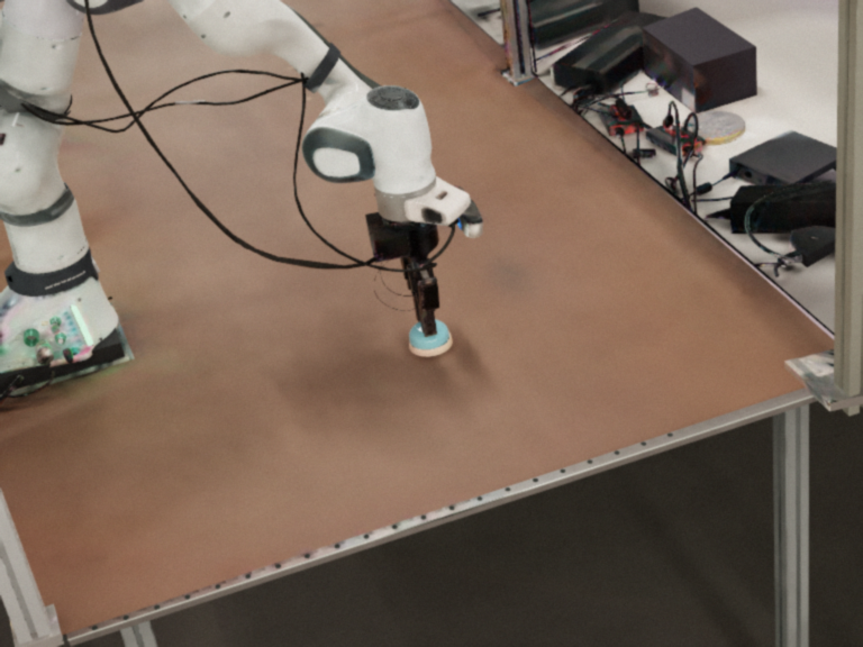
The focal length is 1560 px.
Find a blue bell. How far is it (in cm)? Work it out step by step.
Location: (430, 349)
Edges: (409, 342), (450, 334)
Span in the image = √((450 - 409)² + (342 - 334)²) = 42 px
Actual span ≈ 6.2 cm
Distance from the camera = focal length · actual span / span in the image = 1560 · 6.2 / 42 = 230.3 cm
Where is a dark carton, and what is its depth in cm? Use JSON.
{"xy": [690, 49], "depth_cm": 285.9}
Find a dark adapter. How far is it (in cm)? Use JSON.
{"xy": [811, 248], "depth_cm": 237.6}
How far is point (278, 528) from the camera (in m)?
2.025
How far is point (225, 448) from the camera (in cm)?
218.8
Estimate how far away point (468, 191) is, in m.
2.731
